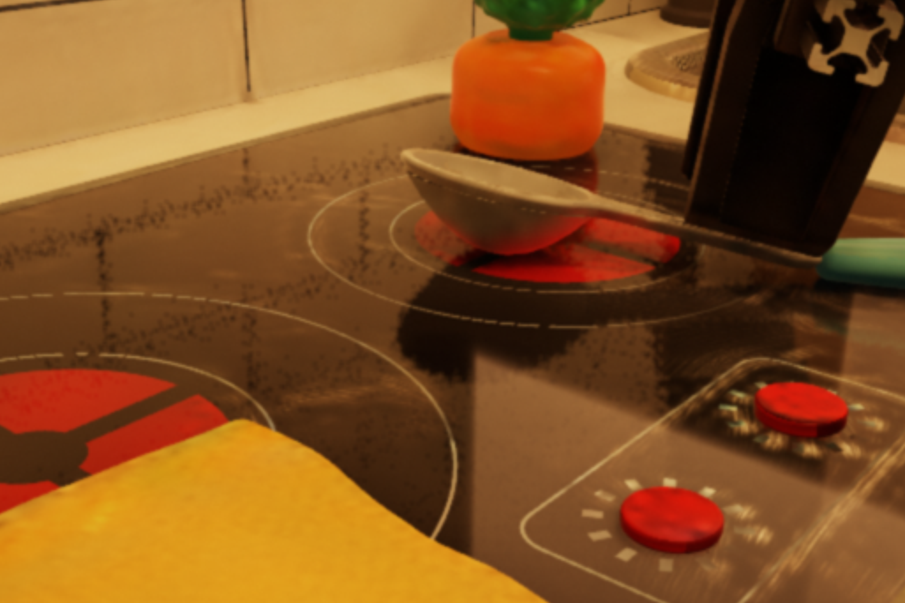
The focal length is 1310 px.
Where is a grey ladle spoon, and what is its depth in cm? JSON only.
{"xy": [484, 205], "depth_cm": 22.1}
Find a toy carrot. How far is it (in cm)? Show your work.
Location: (535, 115)
Endpoints: (462, 45), (597, 49)
Span in the image = sqrt((597 - 462)^2 + (49 - 45)^2) = 135 px
Physical span ≈ 3.2 cm
Distance = focal length * physical span / span in the image = 1310 * 3.2 / 135 = 31.1 cm
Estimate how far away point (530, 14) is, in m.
0.291
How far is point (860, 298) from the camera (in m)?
0.227
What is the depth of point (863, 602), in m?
0.142
